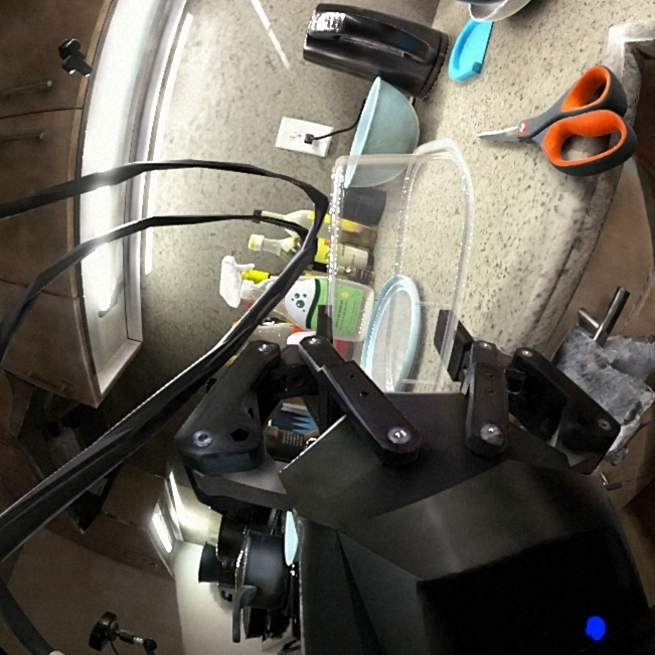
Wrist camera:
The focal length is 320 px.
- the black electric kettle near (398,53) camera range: 15 inches
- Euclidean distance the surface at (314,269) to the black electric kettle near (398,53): 17 inches
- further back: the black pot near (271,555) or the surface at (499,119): The black pot near (271,555)
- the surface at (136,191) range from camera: 27 inches
